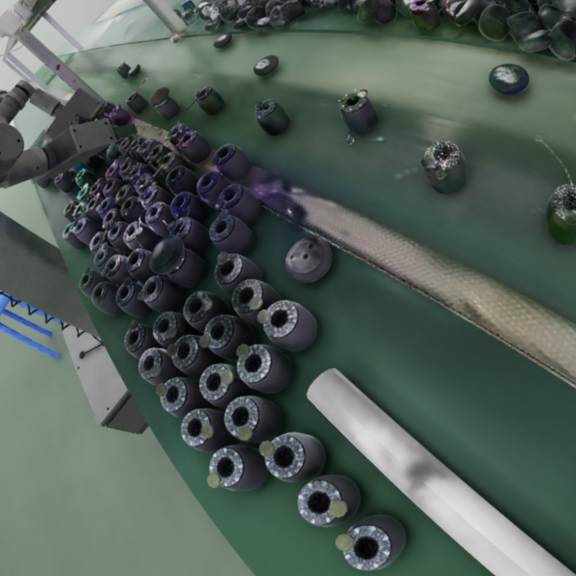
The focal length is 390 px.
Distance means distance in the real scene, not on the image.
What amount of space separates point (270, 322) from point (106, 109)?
1.011 metres

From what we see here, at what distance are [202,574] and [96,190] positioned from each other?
4.145 ft

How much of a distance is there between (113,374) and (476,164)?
107.9 centimetres

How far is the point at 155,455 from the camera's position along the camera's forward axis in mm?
1395

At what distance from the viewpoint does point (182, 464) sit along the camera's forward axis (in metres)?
0.453

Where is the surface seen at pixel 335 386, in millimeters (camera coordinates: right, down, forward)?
(46, 95, 367)

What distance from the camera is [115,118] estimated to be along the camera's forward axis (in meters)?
0.952

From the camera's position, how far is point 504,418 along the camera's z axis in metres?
0.314

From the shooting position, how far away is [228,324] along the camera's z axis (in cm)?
44.9

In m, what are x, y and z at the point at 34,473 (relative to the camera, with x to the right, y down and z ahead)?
(-1.345, 1.079, 1.685)

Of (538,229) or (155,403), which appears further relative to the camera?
(155,403)

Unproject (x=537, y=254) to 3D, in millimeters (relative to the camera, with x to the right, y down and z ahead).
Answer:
(265, -27, 358)

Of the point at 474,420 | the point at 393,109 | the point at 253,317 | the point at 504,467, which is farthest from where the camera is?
the point at 393,109

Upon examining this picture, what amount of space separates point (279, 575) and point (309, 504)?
0.113m

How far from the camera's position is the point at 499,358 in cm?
33.8

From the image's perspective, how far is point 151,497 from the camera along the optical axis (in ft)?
4.323

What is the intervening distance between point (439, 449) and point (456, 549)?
0.101m

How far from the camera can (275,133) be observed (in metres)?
0.630

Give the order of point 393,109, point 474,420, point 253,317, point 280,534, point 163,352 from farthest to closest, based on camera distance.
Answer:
point 393,109
point 163,352
point 253,317
point 280,534
point 474,420

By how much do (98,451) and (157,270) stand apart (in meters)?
1.444

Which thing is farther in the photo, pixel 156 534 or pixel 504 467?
pixel 156 534

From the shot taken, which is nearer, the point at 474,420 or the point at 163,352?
the point at 474,420

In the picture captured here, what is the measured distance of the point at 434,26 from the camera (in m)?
0.540
